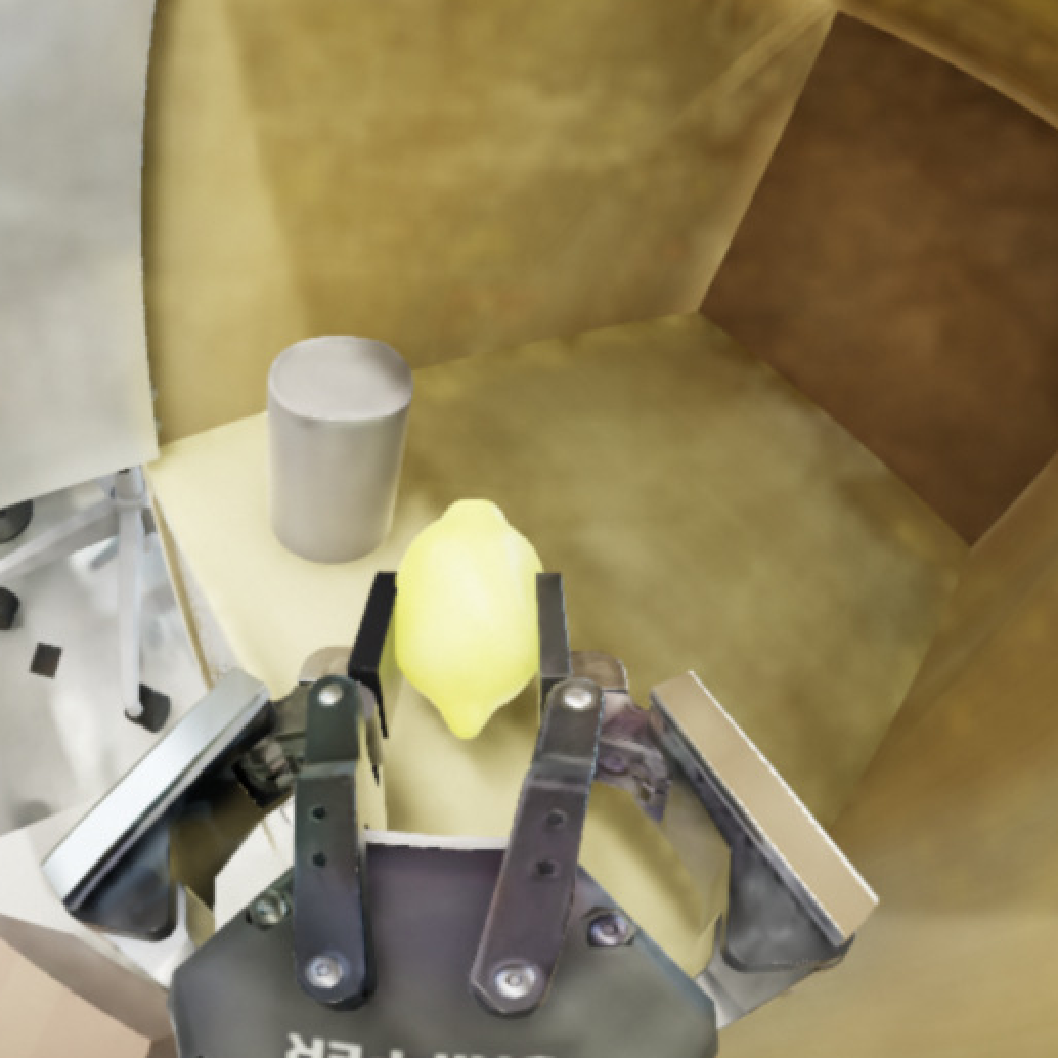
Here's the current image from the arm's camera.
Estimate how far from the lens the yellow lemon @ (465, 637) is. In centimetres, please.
13 centimetres
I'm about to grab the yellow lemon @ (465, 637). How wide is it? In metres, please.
0.04 metres
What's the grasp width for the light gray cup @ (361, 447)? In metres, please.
0.04 metres
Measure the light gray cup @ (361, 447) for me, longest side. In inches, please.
3 inches
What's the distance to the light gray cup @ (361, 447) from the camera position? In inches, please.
6 inches
